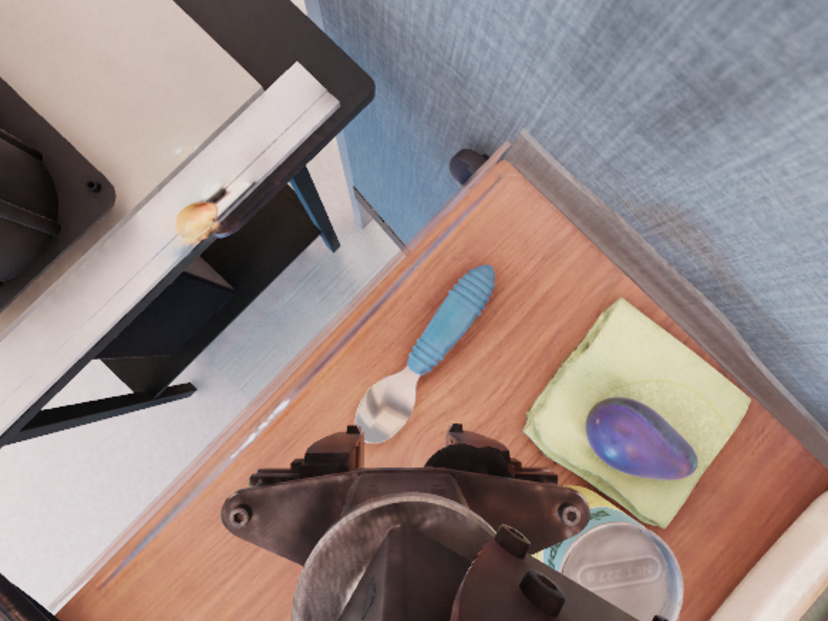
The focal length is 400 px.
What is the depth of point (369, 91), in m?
0.28
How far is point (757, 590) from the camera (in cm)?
24.6
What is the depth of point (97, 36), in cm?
26.0
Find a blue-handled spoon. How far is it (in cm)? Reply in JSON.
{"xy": [464, 304], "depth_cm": 24.6}
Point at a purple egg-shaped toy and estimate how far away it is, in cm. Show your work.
Location: (606, 425)
Edge pixels: (587, 415), (695, 469)
Size in the image = √((695 - 587)² + (469 - 415)²) = 121 px
Physical size ≈ 6.6 cm
Distance from the camera = focal length × physical size / size in the image = 400 × 6.6 / 121 = 21.8 cm
